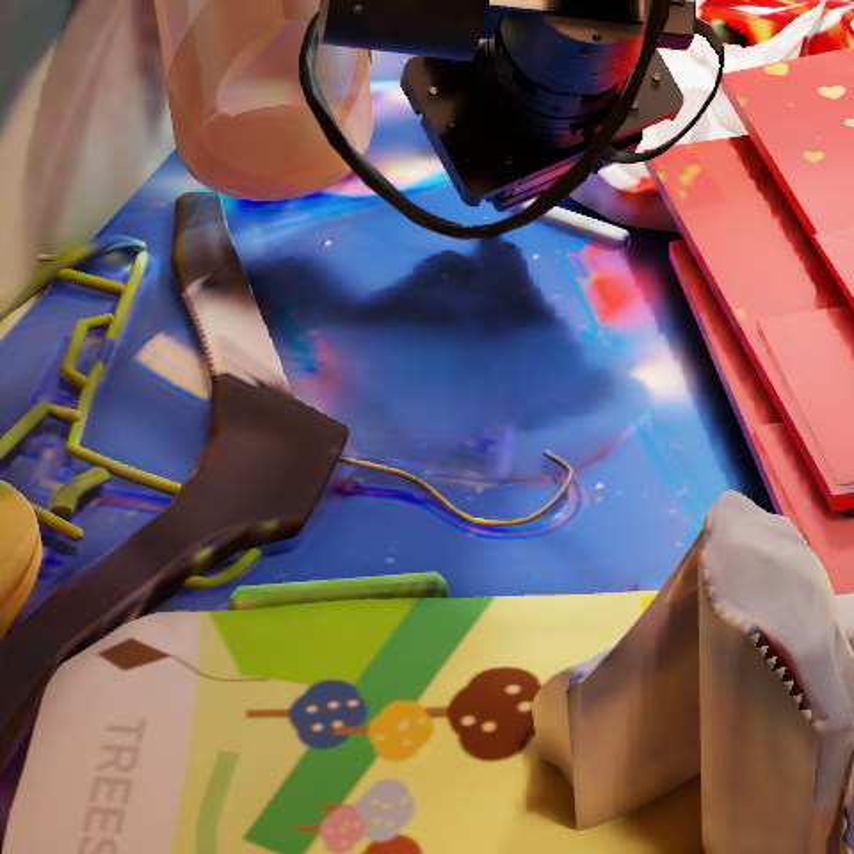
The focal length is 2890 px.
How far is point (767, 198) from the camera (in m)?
1.237
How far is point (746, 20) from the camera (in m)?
1.366
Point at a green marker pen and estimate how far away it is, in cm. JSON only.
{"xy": [420, 588], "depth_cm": 109.8}
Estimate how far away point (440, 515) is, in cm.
114.5
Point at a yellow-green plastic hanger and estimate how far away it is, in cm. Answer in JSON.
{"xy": [88, 248], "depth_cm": 125.7}
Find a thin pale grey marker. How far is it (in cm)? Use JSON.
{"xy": [623, 241], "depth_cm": 127.9}
